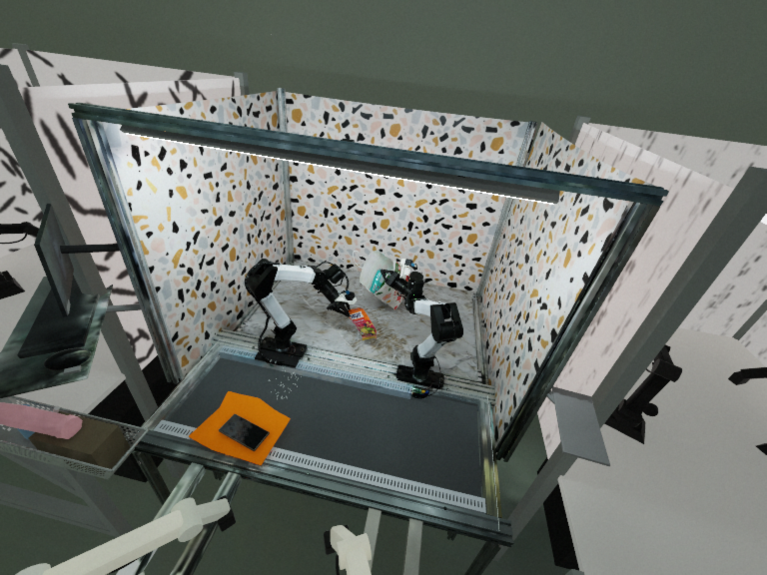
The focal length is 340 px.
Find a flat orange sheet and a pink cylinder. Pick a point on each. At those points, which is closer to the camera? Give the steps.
Flat orange sheet: pixel (247, 409), depth: about 122.8 cm
Pink cylinder: pixel (48, 418), depth: about 95.4 cm
Compare the depths: 95.4 < 122.8
Answer: pink cylinder
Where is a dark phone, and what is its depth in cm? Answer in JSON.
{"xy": [241, 430], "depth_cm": 114.9}
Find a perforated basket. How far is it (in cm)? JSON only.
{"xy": [8, 443], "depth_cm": 95.1}
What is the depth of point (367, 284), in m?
1.720
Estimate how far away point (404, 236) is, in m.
1.969
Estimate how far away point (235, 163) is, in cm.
146.0
